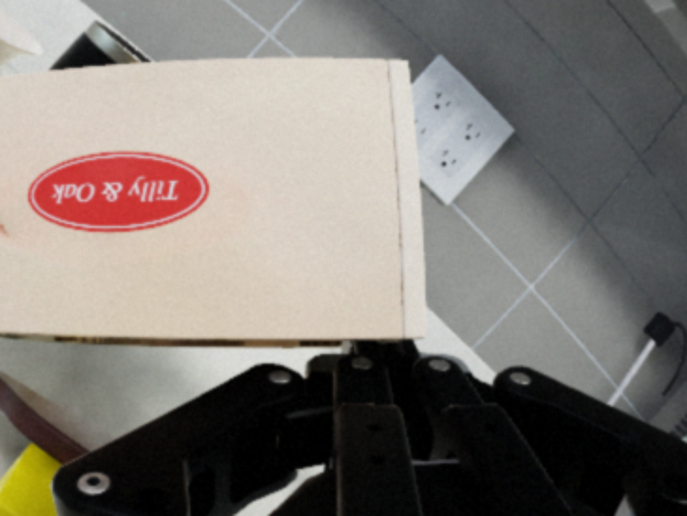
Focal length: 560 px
The nearer to the camera, of the point at (399, 196) and the point at (644, 183), is the point at (399, 196).
Of the point at (290, 183) and the point at (531, 49), the more distant from the viewpoint is the point at (531, 49).
The direct distance between the point at (337, 16) and the point at (290, 183) works out to forty-nine centimetres.
The light wooden box at (275, 168) sits eleven centimetres from the camera.
